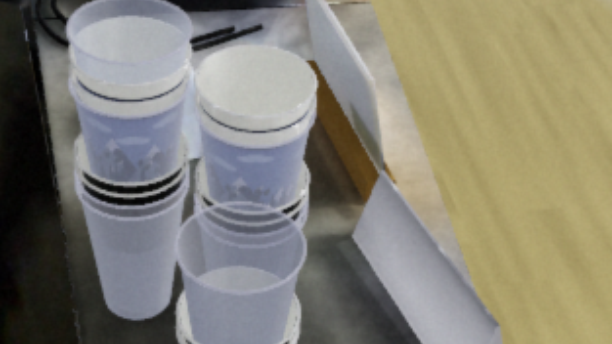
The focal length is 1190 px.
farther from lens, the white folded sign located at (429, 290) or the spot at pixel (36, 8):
The spot at pixel (36, 8).
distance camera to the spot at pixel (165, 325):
105 centimetres.
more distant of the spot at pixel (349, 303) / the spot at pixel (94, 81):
The spot at pixel (349, 303).
